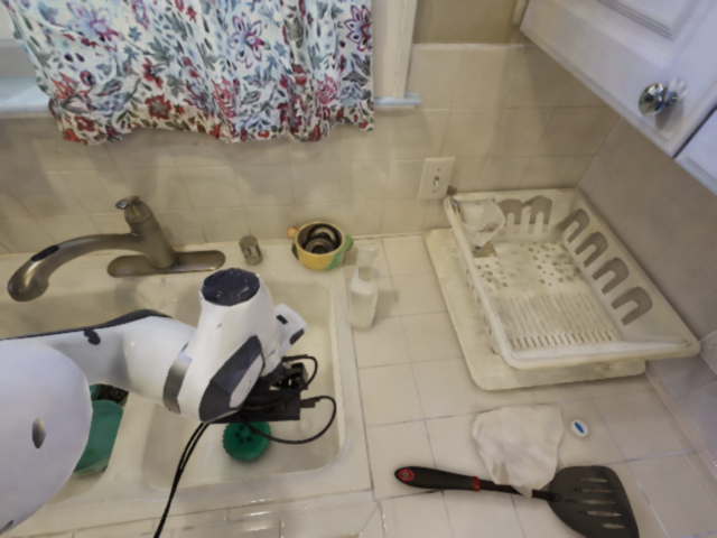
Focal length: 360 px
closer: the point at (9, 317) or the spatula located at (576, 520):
The spatula located at (576, 520)
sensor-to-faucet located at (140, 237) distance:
737 millimeters
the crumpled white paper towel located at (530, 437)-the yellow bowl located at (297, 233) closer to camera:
The crumpled white paper towel
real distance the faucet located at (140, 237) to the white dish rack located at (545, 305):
880 millimeters
